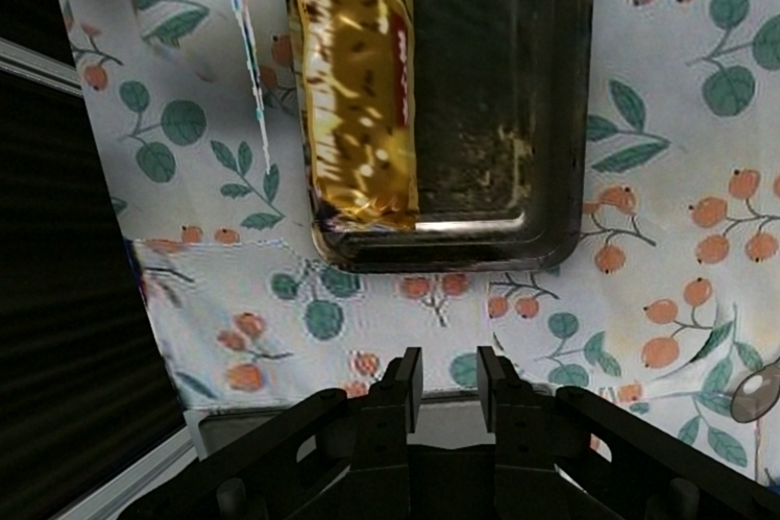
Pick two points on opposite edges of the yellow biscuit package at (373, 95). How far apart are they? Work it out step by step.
True span ≈ 6.4 cm
Opposite edges: (306, 100), (413, 93)
Span in pixels = √((413 − 306)² + (100 − 93)²) = 107 px
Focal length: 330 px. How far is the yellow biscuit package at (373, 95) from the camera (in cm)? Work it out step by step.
Depth = focal length × true span / span in pixels = 330 × 6.4 / 107 = 19.7 cm
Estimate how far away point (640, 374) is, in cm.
25.9
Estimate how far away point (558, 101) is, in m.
0.217
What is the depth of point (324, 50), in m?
0.175
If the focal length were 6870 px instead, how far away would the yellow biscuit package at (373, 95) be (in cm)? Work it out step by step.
Depth = focal length × true span / span in pixels = 6870 × 6.4 / 107 = 410.9 cm
